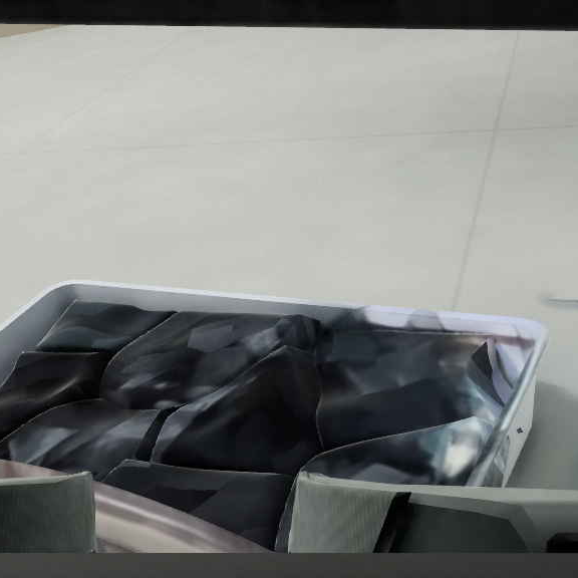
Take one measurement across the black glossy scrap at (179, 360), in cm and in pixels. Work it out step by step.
True size ~ 12.0 cm
Edges: (100, 398), (279, 314)
Size in pixels = sqrt((279 - 100)**2 + (398 - 314)**2) = 198 px
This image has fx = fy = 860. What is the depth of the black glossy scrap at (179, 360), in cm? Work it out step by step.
Depth = focal length * true size / size in pixels = 860 * 12.0 / 198 = 52.1 cm
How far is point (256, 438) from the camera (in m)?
0.445
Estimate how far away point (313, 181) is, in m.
0.872
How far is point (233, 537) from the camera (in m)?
0.219
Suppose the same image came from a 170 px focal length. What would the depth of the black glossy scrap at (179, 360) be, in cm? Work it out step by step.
Depth = focal length * true size / size in pixels = 170 * 12.0 / 198 = 10.3 cm
